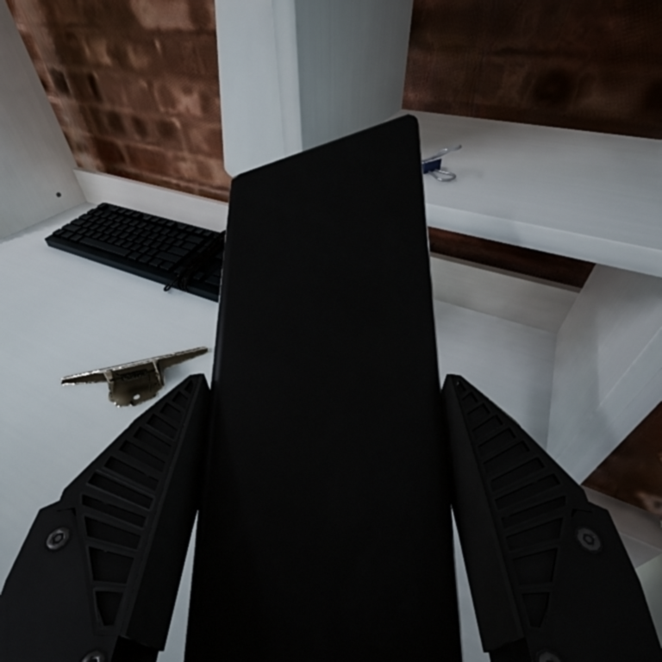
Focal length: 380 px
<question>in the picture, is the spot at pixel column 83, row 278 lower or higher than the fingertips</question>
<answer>higher</answer>
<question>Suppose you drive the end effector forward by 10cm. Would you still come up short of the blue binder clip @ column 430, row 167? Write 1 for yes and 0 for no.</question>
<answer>1</answer>
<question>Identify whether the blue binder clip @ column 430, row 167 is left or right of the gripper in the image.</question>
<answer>right</answer>
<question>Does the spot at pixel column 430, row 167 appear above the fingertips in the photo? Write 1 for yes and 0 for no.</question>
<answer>1</answer>
